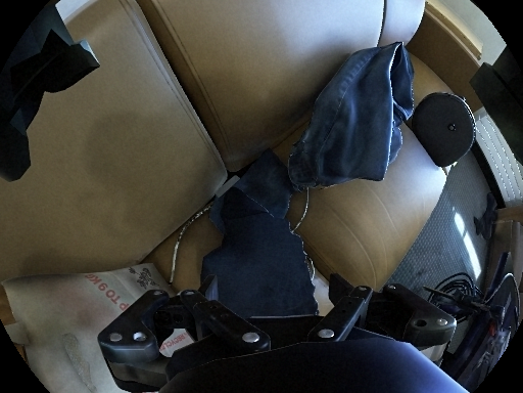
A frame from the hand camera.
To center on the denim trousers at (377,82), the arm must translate right.
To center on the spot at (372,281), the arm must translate right.
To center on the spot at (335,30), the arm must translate right.
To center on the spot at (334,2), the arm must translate right.
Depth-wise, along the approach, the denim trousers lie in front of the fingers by 9.8 centimeters.
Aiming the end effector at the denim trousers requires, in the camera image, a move up.
